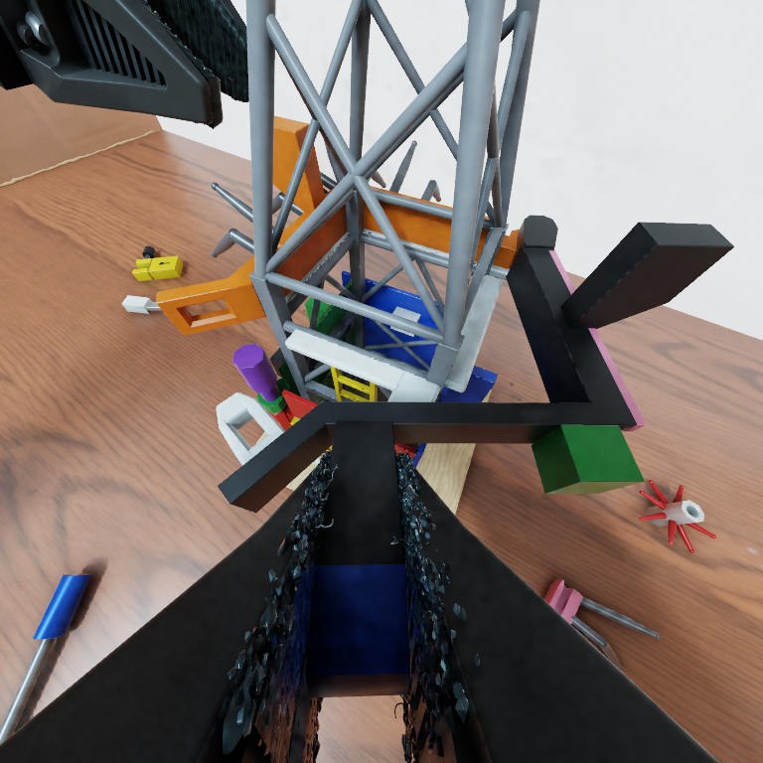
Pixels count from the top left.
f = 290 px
The lateral correction needed for the pink spiked bar at <569, 597> is to the right.
To bring the tool in line with the pylon at <483, 36>, nudge it right.
Relative to the camera, the purple peg at <254, 366> sits at a depth of 5.6 in.
Relative to my fingers, the purple peg at <254, 366> is on my left.
The in-plane displacement between the gripper axis and the spinner at <667, 514> amounts to 9.9 in to the right and 5.8 in down.
On the wrist cam picture, the purple peg at <254, 366> is away from where the fingers aim, vertically, by 0.2 in up.
As shown by the wrist cam, the gripper reaches the pylon at <483, 36> in aim by moving up.
